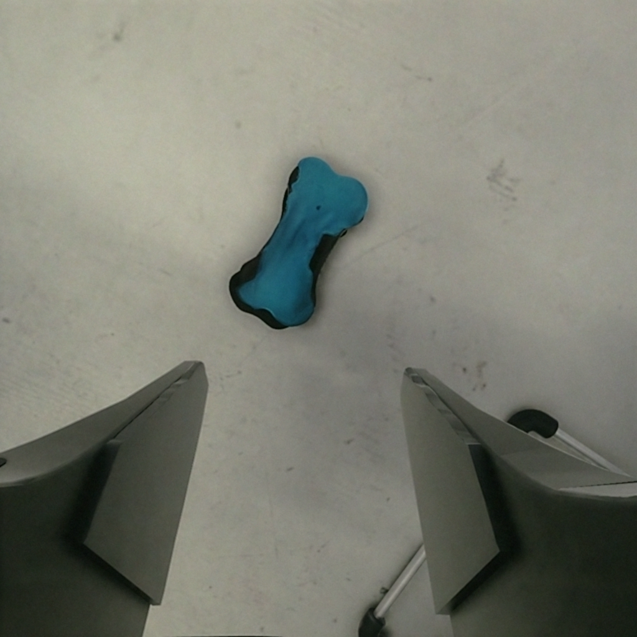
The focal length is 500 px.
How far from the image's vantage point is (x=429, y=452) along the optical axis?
0.386ft

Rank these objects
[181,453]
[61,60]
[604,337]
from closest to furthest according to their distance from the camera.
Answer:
[181,453] → [61,60] → [604,337]

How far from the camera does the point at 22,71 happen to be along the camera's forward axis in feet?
0.759

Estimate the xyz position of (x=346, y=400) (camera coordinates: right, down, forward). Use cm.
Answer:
(1.5, 4.2, 25.5)

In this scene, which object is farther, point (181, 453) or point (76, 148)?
point (76, 148)

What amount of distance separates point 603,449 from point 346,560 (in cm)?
14.9

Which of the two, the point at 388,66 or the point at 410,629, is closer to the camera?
the point at 388,66

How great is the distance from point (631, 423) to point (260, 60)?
26.3 cm

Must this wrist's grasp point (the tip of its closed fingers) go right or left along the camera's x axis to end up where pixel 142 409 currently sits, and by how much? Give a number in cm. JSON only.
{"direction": "left", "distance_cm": 3.3}

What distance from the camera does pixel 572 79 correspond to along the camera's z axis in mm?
240

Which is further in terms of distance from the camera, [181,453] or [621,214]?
[621,214]

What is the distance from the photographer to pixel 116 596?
95mm

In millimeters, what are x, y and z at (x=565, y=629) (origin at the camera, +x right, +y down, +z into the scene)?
(31, 39, 62)

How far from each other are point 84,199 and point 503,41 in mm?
215

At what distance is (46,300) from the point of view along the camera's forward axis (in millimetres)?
244

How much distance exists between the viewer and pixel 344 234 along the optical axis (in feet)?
0.799

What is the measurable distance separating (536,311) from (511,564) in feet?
0.646

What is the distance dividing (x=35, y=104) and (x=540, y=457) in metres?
0.259

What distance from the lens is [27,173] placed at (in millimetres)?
237

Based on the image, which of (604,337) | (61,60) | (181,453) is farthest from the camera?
(604,337)

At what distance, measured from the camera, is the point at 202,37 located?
0.232 m

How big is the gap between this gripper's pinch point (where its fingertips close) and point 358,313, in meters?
0.108

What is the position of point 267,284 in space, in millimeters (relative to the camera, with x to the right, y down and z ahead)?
(-23, -16, 228)

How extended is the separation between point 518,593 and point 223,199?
8.18 inches

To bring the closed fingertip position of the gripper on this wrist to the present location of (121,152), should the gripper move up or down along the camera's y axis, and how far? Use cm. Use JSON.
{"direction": "up", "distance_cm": 9.2}

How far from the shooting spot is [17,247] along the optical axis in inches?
9.48

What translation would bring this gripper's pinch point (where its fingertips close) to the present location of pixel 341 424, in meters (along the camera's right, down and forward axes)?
(0.016, 0.043, 0.111)
